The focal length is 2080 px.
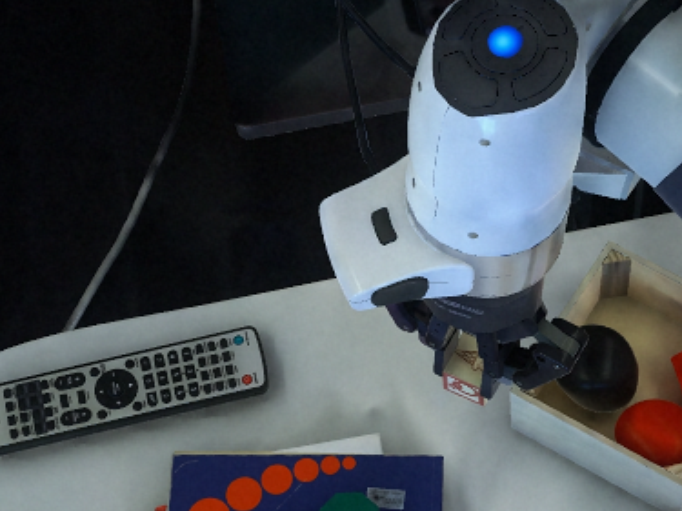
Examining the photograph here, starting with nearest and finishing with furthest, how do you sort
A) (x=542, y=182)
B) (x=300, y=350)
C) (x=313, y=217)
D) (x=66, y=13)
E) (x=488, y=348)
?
1. (x=542, y=182)
2. (x=488, y=348)
3. (x=300, y=350)
4. (x=313, y=217)
5. (x=66, y=13)

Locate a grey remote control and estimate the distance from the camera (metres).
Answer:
[162,386], 1.441 metres

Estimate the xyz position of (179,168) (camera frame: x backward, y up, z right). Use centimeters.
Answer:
(-241.1, 10.1, -18.7)

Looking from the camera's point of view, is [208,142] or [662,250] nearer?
[662,250]

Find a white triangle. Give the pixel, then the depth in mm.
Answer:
(364, 446), 1388 mm

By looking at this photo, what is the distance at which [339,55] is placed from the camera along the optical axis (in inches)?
55.18

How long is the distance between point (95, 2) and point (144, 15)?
0.06 metres

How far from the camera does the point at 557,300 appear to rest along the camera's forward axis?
1.47m

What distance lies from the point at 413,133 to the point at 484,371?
265 millimetres

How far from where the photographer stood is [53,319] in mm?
2337

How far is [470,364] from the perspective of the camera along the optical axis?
128.7 cm

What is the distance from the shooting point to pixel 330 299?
1485 millimetres

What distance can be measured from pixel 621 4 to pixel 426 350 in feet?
1.58

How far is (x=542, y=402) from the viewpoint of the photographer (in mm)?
1369

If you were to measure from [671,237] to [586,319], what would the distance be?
90 millimetres

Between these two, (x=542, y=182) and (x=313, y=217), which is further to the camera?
(x=313, y=217)

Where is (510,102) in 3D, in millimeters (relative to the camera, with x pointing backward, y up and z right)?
(-973, 71, 79)

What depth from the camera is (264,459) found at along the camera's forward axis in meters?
1.39

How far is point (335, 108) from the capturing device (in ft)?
4.54
